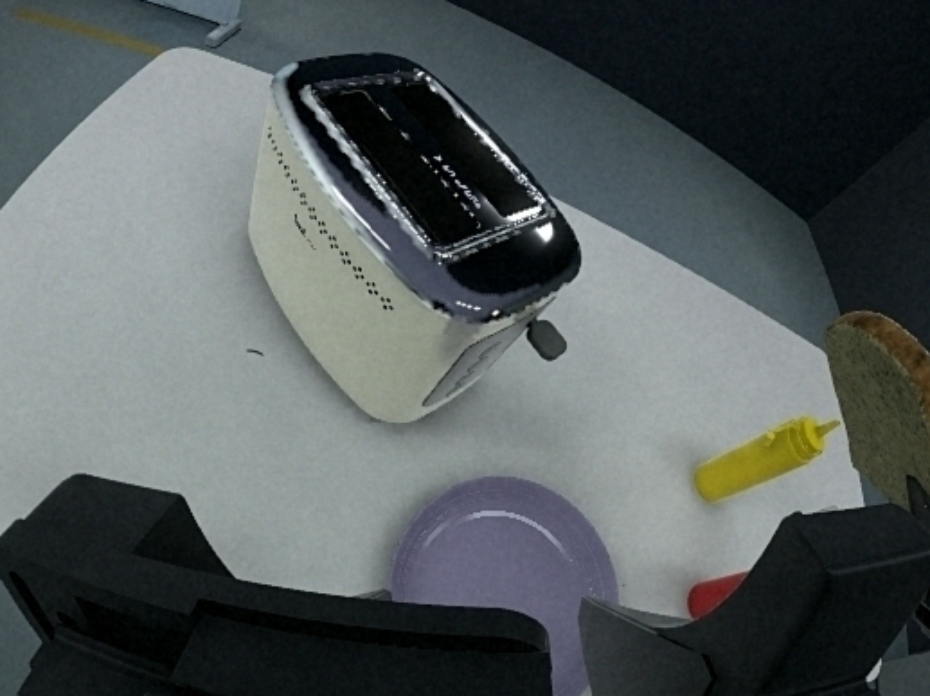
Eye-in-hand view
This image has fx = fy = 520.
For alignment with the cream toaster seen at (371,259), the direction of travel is left.
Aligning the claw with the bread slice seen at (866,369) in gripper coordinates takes 20.6 cm to the right and 2.4 cm up.
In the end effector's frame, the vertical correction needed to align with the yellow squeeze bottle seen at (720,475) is 18.7 cm down.
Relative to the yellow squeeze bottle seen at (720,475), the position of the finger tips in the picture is lower.
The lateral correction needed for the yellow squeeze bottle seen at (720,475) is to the right.
